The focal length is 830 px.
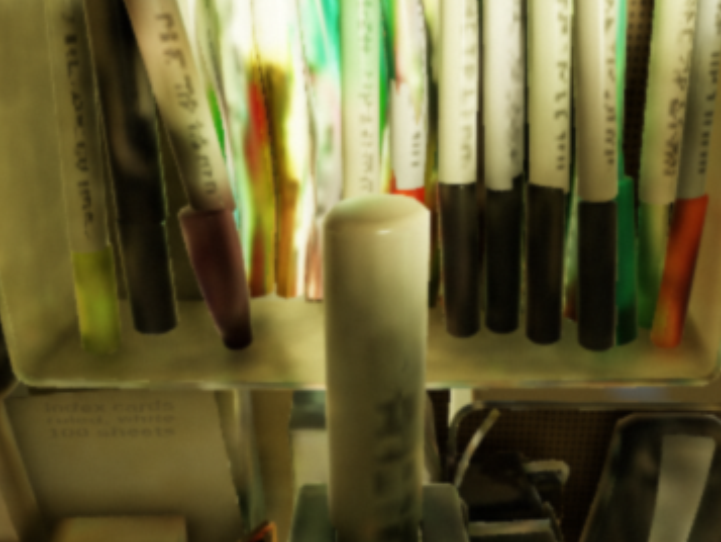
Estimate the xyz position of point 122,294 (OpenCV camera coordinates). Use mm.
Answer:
(-91, 9, 315)

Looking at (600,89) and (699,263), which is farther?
(699,263)

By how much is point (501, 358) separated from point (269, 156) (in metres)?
0.101

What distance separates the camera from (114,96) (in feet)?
0.786

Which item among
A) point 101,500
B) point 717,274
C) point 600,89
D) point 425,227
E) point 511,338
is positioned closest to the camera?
point 425,227

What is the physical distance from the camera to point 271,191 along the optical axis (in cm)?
27.5

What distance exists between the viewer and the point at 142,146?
0.247 meters

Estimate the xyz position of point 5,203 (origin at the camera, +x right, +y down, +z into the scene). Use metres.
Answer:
(-0.111, -0.021, 0.259)

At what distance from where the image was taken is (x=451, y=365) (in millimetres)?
271

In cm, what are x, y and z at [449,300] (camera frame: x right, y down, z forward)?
(2.9, 0.9, 26.6)

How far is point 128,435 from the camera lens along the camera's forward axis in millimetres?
307

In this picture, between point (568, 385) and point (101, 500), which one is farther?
point (101, 500)

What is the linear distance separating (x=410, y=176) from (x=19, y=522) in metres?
0.190

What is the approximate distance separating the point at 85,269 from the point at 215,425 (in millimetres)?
77

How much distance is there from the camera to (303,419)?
28.5cm

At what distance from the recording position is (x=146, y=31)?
22.6 centimetres

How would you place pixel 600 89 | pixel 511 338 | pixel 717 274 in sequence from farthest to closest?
pixel 511 338 → pixel 717 274 → pixel 600 89

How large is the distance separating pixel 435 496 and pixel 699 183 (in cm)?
16.3

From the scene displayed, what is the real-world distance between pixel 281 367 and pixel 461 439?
9.4 cm

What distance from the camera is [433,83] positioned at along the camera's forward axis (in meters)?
0.254

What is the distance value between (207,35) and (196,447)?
0.149 meters

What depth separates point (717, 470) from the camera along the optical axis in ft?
0.947

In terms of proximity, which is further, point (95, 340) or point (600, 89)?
point (95, 340)
